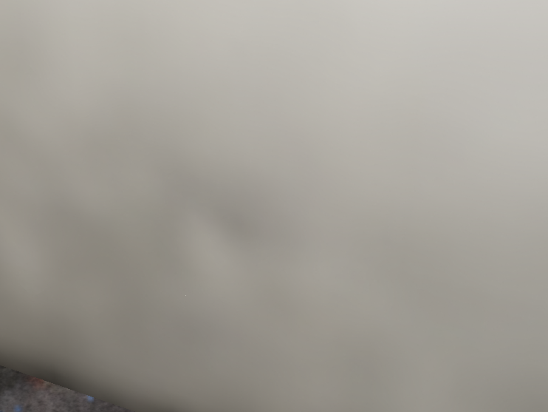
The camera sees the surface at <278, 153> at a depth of 3.57 m.
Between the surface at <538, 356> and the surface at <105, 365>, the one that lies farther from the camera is the surface at <105, 365>.
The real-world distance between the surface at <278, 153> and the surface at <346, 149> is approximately 0.19 m.
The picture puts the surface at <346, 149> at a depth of 3.48 m.
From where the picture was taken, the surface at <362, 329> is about 3.79 m away.
